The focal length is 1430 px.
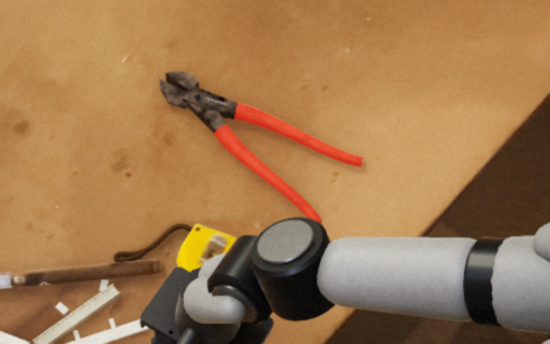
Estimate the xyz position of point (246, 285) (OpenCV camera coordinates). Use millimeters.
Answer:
(-22, 89, 1123)

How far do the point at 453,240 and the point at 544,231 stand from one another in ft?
0.251

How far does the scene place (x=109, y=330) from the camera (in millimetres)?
1344

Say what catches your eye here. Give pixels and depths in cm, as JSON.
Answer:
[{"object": "brown rod", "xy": [14, 277], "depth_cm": 135.2}, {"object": "long plastic strip", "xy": [96, 305], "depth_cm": 135.0}, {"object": "red handled cutting pliers", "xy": [186, 87], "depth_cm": 143.8}]

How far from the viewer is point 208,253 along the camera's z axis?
1.357m

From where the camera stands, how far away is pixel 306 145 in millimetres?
1428

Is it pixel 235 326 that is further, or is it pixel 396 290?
pixel 235 326

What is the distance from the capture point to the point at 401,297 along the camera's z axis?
1.042 meters

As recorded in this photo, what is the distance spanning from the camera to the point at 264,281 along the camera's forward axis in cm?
108.7

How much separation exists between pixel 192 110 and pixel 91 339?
257 mm

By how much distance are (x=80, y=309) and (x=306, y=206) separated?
24.1 centimetres

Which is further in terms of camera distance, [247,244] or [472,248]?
[247,244]

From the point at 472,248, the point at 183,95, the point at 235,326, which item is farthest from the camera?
the point at 183,95

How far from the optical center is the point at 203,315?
1163mm

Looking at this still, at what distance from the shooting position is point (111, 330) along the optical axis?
4.410 ft

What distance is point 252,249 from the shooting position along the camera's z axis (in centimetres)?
110.3

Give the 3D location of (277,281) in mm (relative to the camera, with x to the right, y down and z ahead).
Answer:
(2, 83, 1079)
